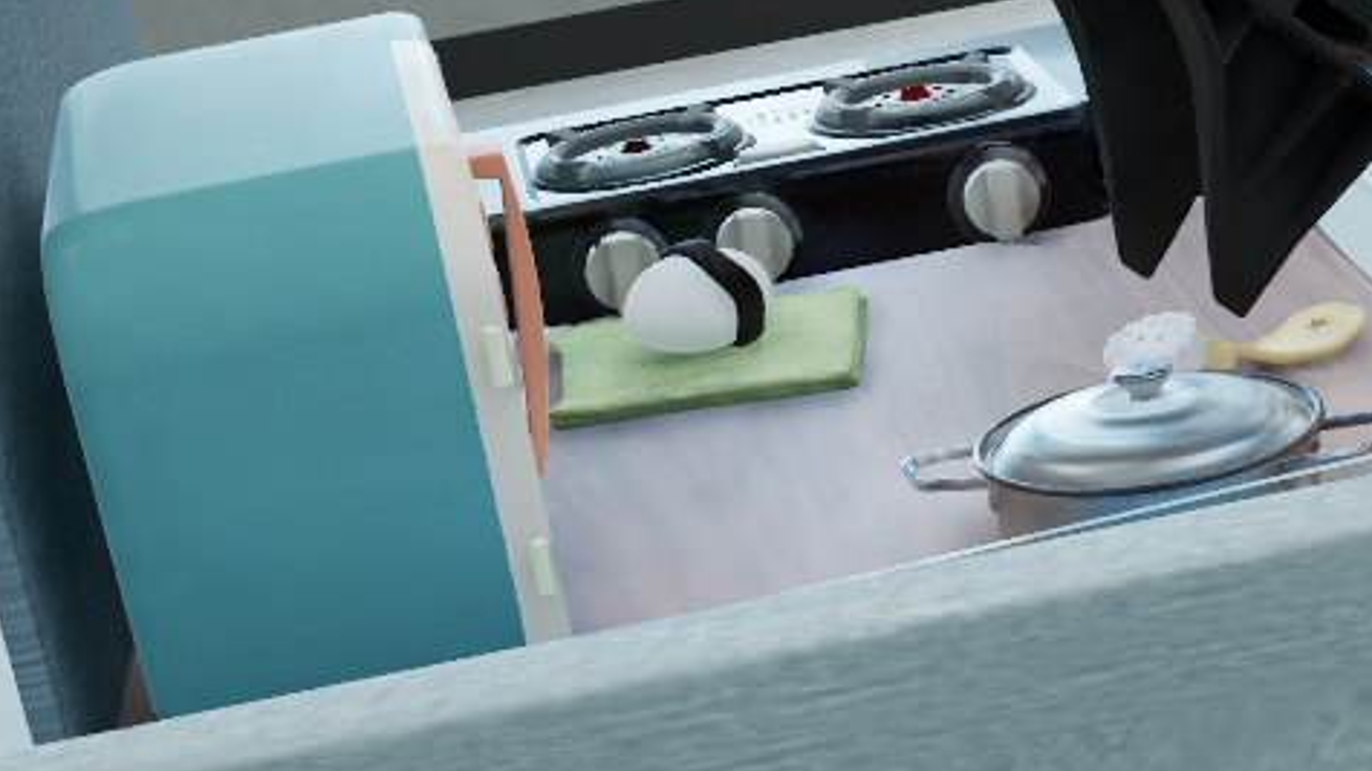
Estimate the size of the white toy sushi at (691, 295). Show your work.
True span ≈ 4.9 cm
Edge pixels: (627, 295), (771, 295)
Apparent span = 771 − 627 = 144 px
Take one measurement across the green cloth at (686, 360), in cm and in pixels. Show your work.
True span ≈ 10.5 cm
Edge pixels: (560, 379), (865, 335)
Apparent span = √((865 − 560)² + (379 − 335)²) = 308 px
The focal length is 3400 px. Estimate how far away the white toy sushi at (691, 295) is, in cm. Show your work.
Depth = focal length × true span / apparent span = 3400 × 4.9 / 144 = 115.7 cm
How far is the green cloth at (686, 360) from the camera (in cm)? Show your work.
Depth = focal length × true span / apparent span = 3400 × 10.5 / 308 = 115.9 cm
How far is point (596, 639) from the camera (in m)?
0.61
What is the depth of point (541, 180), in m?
1.29
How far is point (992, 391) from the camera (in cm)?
110.0
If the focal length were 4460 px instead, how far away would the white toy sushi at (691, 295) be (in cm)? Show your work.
Depth = focal length × true span / apparent span = 4460 × 4.9 / 144 = 151.8 cm
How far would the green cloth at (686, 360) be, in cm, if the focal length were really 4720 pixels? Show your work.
Depth = focal length × true span / apparent span = 4720 × 10.5 / 308 = 160.9 cm
